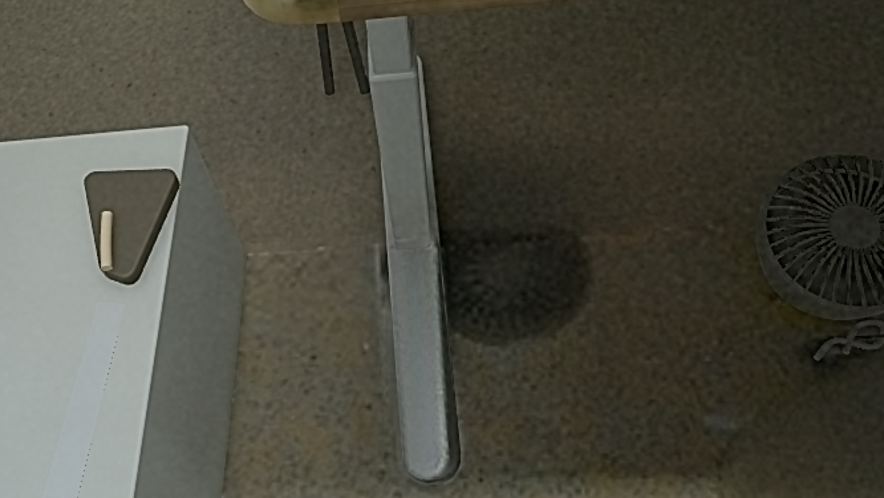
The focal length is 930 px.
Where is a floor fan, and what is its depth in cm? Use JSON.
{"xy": [836, 226], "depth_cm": 112.3}
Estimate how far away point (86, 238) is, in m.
1.007
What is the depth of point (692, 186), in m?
1.275
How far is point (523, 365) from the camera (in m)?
1.198
